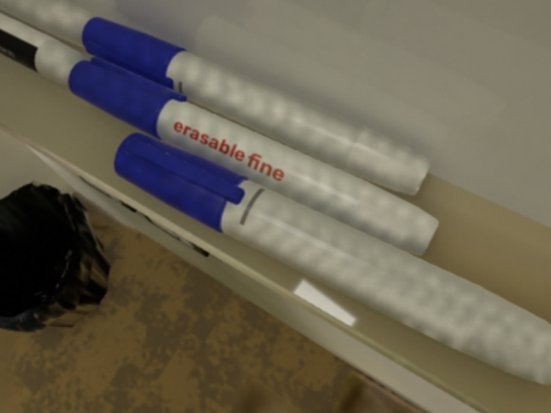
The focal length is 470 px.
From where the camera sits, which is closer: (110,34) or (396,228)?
(396,228)

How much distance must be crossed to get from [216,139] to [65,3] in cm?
10.1

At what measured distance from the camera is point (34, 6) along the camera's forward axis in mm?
192

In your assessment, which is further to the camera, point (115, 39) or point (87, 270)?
point (87, 270)

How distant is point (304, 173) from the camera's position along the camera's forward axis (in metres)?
0.145

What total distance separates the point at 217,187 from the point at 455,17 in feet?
0.245

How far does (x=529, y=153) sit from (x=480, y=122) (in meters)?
0.015

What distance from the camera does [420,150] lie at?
15.1 centimetres

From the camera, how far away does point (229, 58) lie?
168 mm

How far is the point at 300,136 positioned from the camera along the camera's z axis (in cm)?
15.5

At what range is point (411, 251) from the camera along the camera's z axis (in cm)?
14.1

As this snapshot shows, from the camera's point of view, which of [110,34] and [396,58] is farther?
[110,34]

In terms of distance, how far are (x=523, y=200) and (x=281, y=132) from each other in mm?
76

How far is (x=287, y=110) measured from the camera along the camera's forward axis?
0.156 m

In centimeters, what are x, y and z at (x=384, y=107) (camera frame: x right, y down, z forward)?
(3.2, -3.0, 14.3)

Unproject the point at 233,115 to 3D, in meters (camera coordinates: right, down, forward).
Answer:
(-0.015, -0.032, 0.165)

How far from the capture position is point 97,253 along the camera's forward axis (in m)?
0.886
